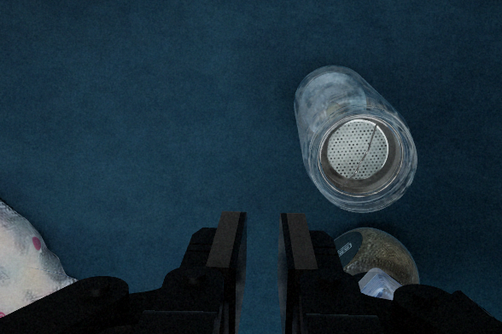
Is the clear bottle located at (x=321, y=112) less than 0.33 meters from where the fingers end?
yes

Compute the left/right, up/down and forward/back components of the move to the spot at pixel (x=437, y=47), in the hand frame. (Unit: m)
right 0.145 meters; up 0.024 meters; forward 0.355 meters

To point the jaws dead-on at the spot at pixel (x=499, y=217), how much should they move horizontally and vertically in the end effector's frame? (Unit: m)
right 0.215 meters; down 0.131 meters

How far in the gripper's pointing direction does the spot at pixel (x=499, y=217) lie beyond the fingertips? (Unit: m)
0.354 meters

